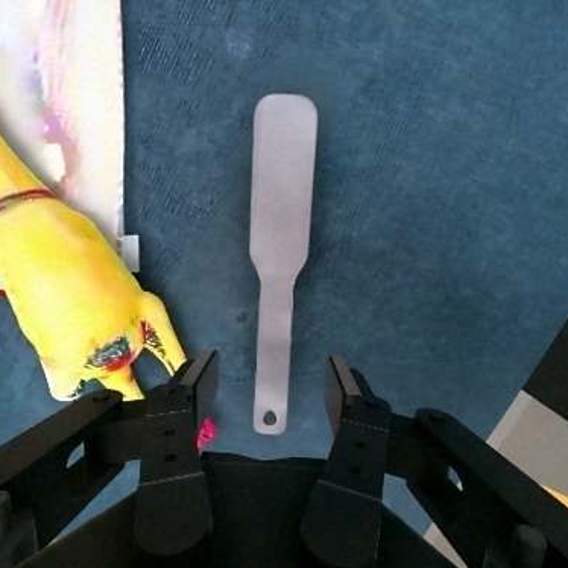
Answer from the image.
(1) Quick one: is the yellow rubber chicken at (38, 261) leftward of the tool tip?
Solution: Yes.
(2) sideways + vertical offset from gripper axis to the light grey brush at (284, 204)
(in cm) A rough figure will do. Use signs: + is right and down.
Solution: [1, -8]
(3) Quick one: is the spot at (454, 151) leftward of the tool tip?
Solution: No.
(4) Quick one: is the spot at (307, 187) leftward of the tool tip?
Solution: No.
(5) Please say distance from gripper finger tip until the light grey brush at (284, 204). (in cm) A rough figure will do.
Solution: 11
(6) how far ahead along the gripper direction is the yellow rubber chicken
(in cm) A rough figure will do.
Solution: 4
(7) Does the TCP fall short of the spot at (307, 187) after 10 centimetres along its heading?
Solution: No.
